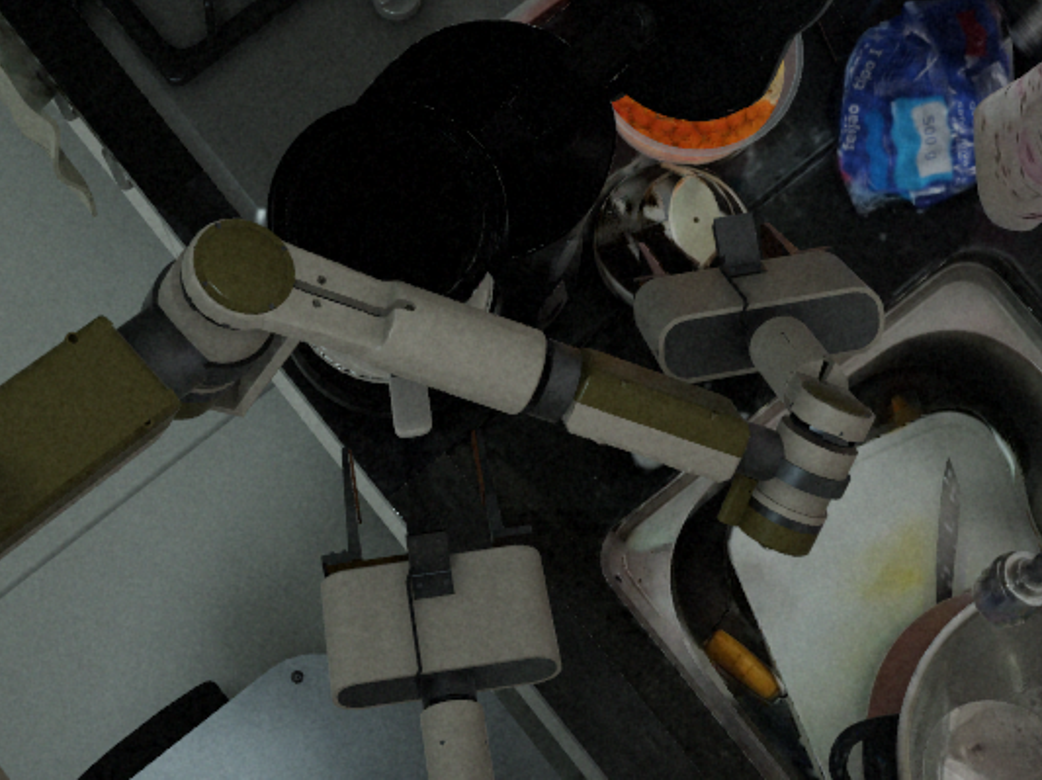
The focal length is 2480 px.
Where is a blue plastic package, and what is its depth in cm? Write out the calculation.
Location: (908, 130)
Edges: (910, 0), (936, 203)
Apparent size = sqrt((936 - 910)**2 + (203 - 0)**2) = 205 px
Physical size ~ 16.0 cm
Depth = focal length * physical size / apparent size = 2480 * 16.0 / 205 = 193.6 cm
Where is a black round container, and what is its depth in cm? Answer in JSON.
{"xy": [341, 198], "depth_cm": 167.7}
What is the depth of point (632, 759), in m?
1.841
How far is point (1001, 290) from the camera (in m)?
1.970
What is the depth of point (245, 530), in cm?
279.0
